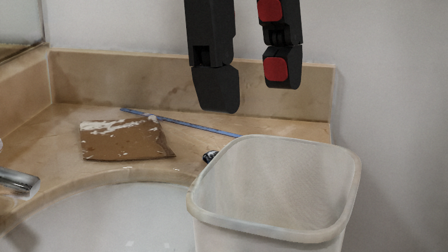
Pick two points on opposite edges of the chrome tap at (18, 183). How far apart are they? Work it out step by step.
Physical span ≈ 3.0 cm
Endpoints: (15, 198), (21, 171)
Span in the image = √((21 - 15)² + (198 - 171)²) = 28 px
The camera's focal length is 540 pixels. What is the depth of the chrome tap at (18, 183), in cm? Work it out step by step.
Depth = focal length · physical span / span in the image = 540 · 3.0 / 28 = 57.9 cm
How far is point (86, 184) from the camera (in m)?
0.73
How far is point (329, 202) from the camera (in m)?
0.56
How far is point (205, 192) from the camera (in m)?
0.49
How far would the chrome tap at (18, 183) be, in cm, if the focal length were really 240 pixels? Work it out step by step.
Depth = focal length · physical span / span in the image = 240 · 3.0 / 28 = 25.7 cm
